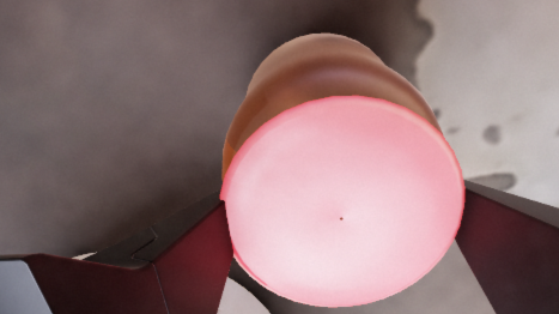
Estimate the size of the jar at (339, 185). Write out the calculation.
Actual size ≈ 7.7 cm
Opposite edges: (287, 298), (394, 70)
Apparent size = √((394 − 287)² + (298 − 70)²) = 252 px
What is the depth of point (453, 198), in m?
0.094
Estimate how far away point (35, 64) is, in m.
0.202
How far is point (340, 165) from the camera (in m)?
0.089
